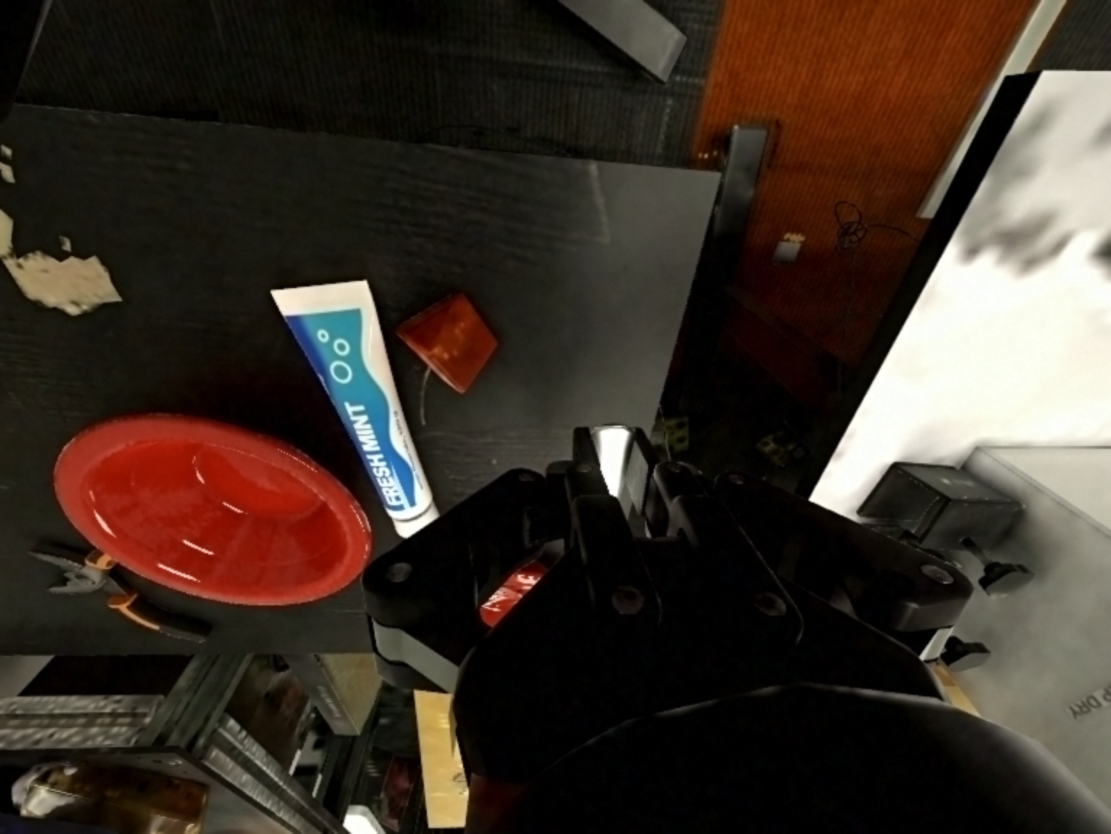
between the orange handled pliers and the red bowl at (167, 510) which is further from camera The orange handled pliers
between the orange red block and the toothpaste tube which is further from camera The toothpaste tube
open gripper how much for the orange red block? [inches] Approximately 1.8 in
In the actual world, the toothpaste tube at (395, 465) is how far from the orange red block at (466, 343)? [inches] Approximately 3.9 in
